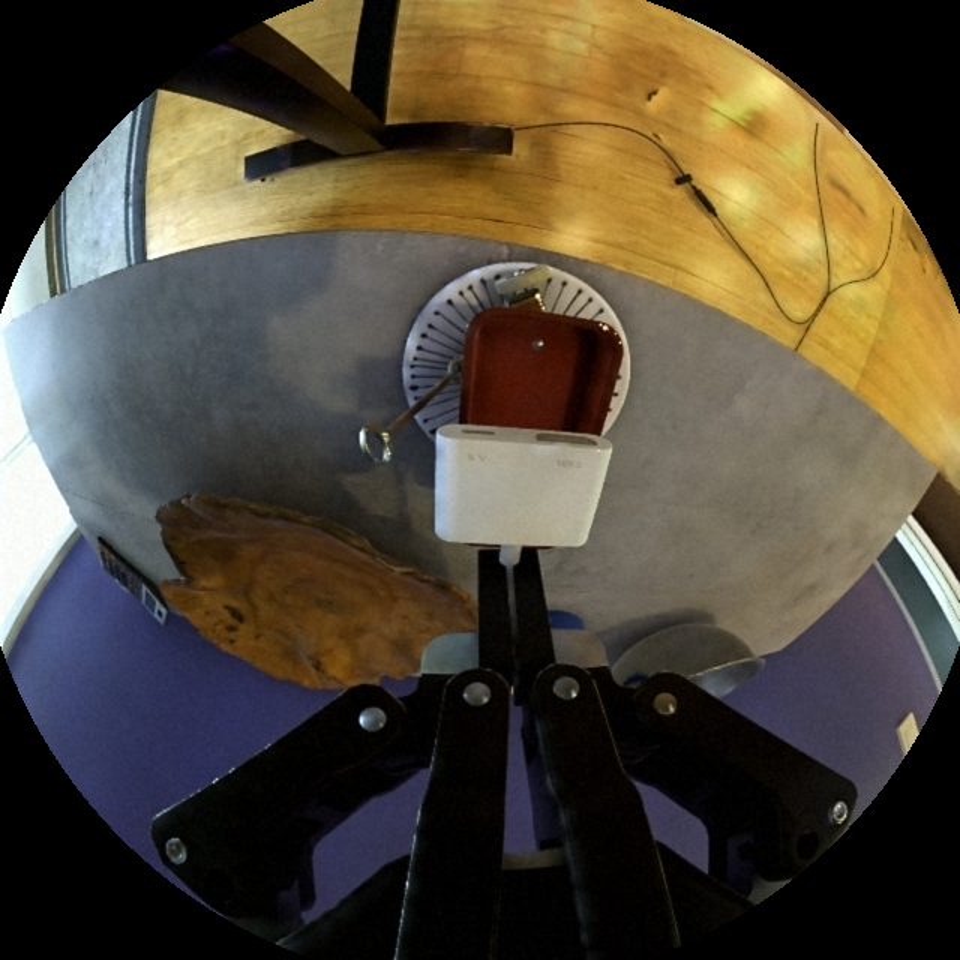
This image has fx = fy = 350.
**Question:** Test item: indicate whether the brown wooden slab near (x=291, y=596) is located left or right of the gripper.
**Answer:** left

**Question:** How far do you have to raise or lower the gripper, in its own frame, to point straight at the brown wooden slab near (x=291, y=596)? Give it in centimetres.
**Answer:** down by 14.6 centimetres

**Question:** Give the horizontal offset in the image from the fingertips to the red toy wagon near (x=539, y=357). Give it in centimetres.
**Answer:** right by 1.3 centimetres

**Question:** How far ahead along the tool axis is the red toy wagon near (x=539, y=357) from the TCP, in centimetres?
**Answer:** 5.1 centimetres

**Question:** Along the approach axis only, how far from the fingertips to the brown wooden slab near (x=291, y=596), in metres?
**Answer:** 0.108 metres

